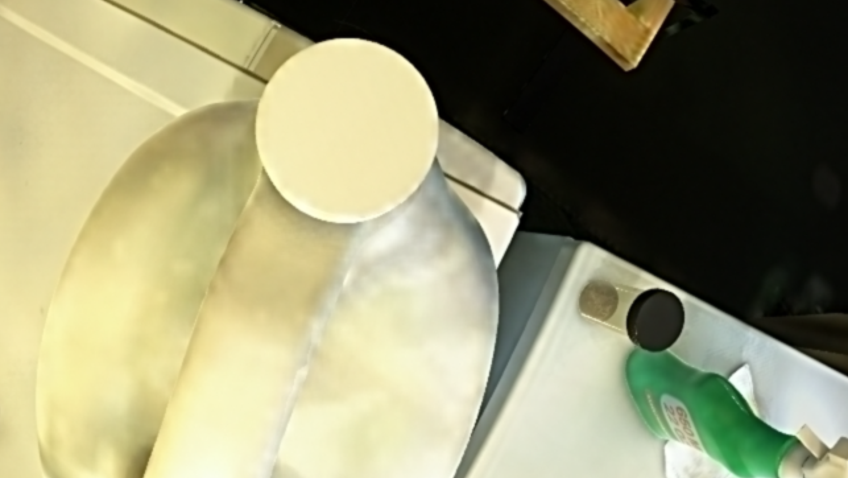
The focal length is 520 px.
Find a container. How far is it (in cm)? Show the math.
Location: (335, 103)
Opposite edges: (282, 194), (411, 64)
Apparent size = √((411 − 282)² + (194 − 64)²) = 183 px
Physical size ≈ 3.3 cm
Distance from the camera = focal length × physical size / apparent size = 520 × 3.3 / 183 = 9.4 cm
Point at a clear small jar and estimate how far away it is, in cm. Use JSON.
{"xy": [611, 309], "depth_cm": 40.2}
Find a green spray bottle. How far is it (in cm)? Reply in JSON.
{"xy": [737, 443], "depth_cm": 33.3}
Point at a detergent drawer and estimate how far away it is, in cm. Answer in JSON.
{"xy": [482, 161], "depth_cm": 36.3}
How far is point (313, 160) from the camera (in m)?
0.088
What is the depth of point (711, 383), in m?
0.364
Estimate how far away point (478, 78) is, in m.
1.428
